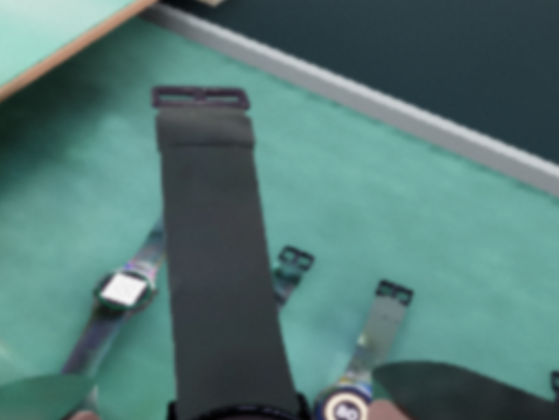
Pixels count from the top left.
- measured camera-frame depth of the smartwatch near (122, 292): 44.8 cm
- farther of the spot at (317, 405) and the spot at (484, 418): The spot at (317, 405)
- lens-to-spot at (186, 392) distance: 12.0 cm
